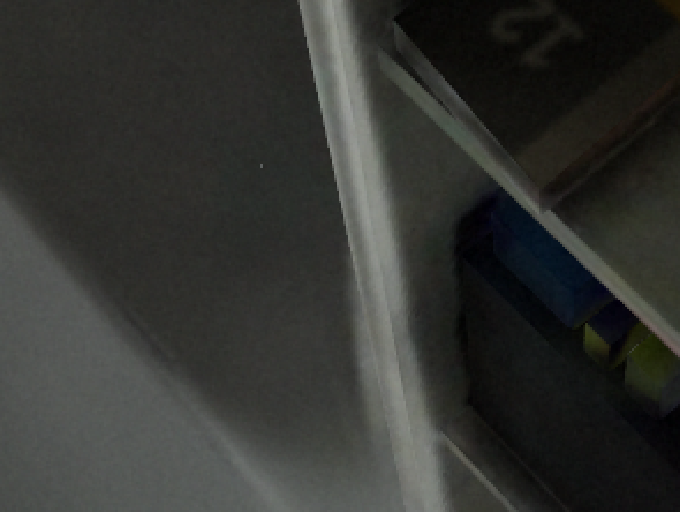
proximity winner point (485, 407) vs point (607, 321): point (607, 321)
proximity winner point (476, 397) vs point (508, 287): point (508, 287)
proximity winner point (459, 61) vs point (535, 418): point (459, 61)
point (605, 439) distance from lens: 26 in
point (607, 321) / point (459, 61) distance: 6 in
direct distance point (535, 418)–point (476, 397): 2 in
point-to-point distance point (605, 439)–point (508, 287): 2 in
